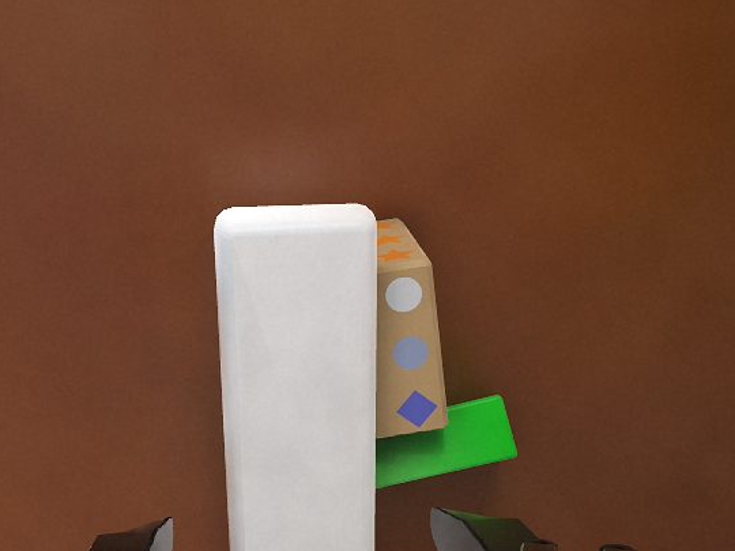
For alignment with pixel (195, 75), how much vertical motion in the tool frame does the gripper need? Answer in a sentence. The vertical component of pixel (195, 75)'s offset from the gripper axis, in the wrist image, is 12.7 centimeters up.
Estimate the vertical offset, in the tool frame, from the end-effector axis to pixel (674, 123). Answer in a sentence. Measured in the wrist cam image, pixel (674, 123)'s vertical distance from the end effector's aim line is 11.3 centimeters up.
does the gripper need to shift right to line up with pixel (195, 75)
(yes/no) No
Sideways distance, fingertips to pixel (674, 123)? Answer in a sentence. The side offset from the fingertips to pixel (674, 123) works out to 12.4 centimeters right.
Along the approach vector, what's the offset from the TCP to pixel (674, 123)? Answer in a sentence. The axial distance from the jaws to pixel (674, 123) is 5.5 centimeters.
What distance separates pixel (195, 75) from the camera? Answer in a sentence. Looking through the camera, pixel (195, 75) is about 27.4 centimeters away.
